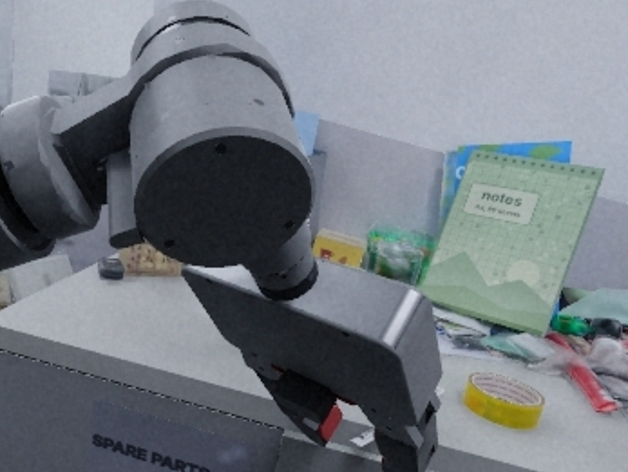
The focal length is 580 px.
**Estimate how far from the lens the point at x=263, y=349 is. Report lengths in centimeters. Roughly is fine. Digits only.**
46

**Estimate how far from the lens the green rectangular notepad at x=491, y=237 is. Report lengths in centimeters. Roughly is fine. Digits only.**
106

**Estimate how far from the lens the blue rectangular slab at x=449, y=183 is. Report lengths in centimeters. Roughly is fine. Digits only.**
115

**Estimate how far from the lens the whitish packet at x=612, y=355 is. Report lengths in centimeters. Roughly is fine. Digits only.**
91

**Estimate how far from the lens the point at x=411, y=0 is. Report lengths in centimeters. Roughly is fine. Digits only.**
118

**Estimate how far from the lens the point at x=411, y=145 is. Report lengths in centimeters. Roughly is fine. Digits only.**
119

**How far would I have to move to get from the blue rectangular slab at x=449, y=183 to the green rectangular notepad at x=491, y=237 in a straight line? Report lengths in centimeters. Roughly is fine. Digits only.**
15

